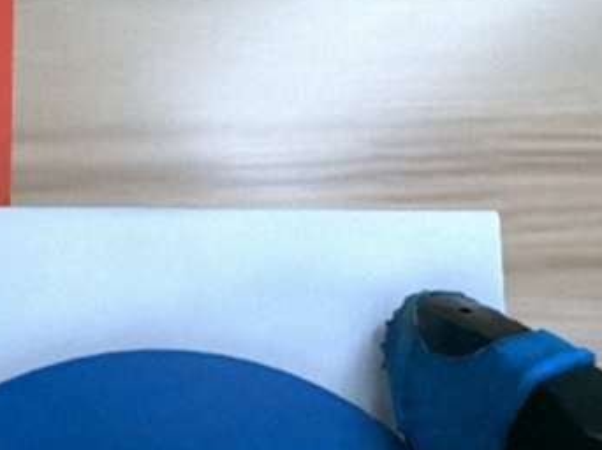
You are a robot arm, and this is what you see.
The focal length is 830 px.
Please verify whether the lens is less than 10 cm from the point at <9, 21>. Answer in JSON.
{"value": false}
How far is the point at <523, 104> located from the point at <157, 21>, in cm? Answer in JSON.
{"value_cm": 9.6}
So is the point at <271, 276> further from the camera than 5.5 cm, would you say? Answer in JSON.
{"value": true}
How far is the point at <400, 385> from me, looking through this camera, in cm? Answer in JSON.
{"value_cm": 11.5}
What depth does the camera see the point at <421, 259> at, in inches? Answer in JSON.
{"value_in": 5.0}
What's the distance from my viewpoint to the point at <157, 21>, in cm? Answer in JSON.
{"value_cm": 21.0}
